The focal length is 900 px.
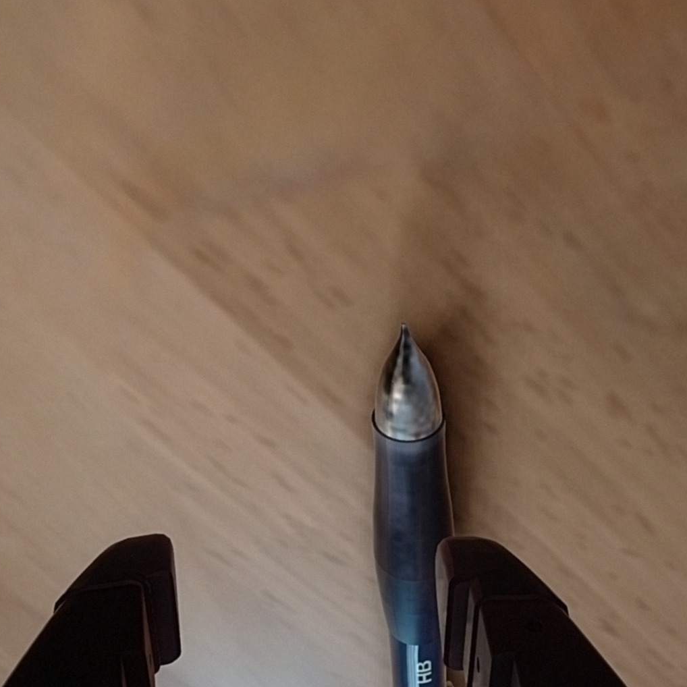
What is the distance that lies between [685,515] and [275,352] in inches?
2.94

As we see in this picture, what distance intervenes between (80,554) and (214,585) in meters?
0.03

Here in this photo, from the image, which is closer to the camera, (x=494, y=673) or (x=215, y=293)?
(x=494, y=673)

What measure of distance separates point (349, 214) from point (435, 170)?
0.01 metres

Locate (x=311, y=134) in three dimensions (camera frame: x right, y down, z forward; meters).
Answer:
(-0.004, -0.026, 0.112)

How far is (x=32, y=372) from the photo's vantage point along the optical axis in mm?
136

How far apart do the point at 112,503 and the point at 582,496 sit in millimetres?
78

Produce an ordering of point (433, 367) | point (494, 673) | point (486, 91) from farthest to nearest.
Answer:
point (433, 367) > point (486, 91) > point (494, 673)

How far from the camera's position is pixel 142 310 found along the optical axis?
12.9cm

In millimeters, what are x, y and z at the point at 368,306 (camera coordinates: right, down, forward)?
(3, -5, 128)

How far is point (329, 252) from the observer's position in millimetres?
122

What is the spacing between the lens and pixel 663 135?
0.11 metres

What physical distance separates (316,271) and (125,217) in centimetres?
2.7

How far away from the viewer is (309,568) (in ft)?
0.53

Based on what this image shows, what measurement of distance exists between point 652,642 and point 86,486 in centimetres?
10.8

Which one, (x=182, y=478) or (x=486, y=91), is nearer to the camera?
(x=486, y=91)

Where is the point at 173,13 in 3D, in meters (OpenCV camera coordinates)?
(-0.020, -0.038, 0.103)

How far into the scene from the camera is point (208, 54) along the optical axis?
4.17 inches

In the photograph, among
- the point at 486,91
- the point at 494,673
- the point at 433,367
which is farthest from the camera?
the point at 433,367

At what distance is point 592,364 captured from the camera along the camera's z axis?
13.4 cm

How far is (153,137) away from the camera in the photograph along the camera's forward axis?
11.2 cm

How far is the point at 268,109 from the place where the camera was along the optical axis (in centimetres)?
11.0

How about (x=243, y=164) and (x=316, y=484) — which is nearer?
(x=243, y=164)
